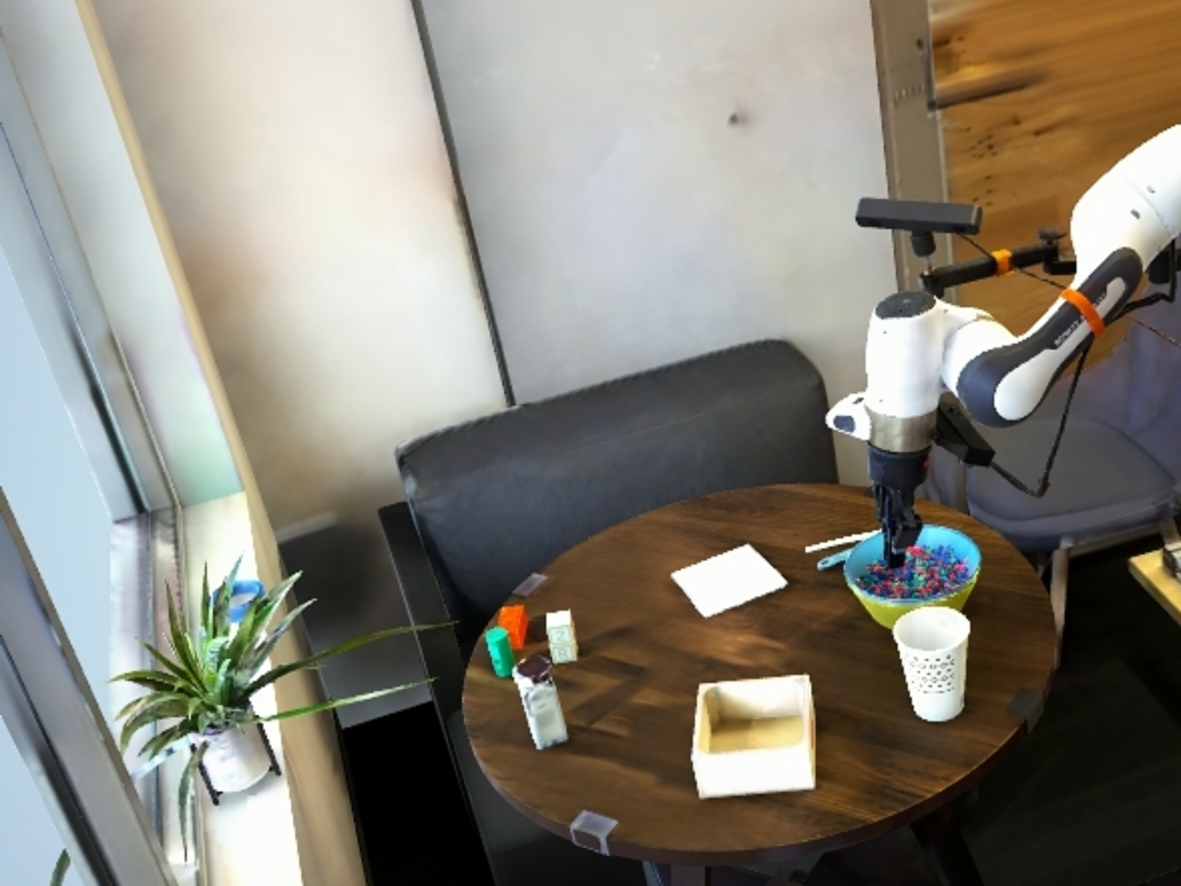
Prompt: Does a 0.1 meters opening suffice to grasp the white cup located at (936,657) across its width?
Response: Yep

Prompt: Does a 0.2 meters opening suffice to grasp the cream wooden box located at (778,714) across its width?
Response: Yep

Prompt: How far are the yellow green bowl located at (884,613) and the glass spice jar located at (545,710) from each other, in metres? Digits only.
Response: 0.44

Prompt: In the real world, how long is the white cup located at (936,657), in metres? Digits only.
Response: 0.13

